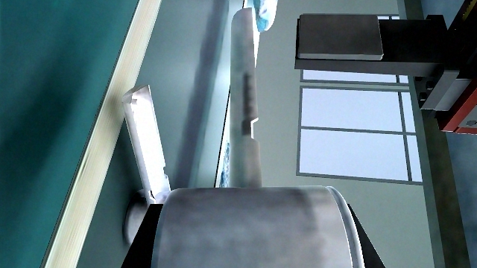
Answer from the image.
**Q: lateral offset of the point at (59, 63) from the end effector's fingertips.
A: right by 0.111 m
B: left by 0.111 m**
B: left by 0.111 m

**What left-right shift would put the TCP in line with the point at (147, 193)?
A: left by 0.079 m
B: right by 0.079 m**
A: left by 0.079 m

**Up or down, in the image from the gripper's camera, to point the fingers at the point at (59, 63)?
A: down
B: up**
B: up

**How far must I push the gripper forward so the fingertips line up with the point at (59, 63)?
A: 0.058 m
B: 0.093 m
C: 0.036 m**
B: 0.093 m

**how far forward must the claw go to be level with the point at (201, 172)
A: 0.562 m
B: 0.377 m**
B: 0.377 m

**In which lateral direction, left or right, does the point at (201, 172) sit relative to the gripper?
A: left
B: right**
A: left

**What distance along the pointing axis separates the jaws from the point at (147, 193)?
A: 0.179 m
B: 0.372 m
C: 0.258 m
D: 0.124 m**
D: 0.124 m

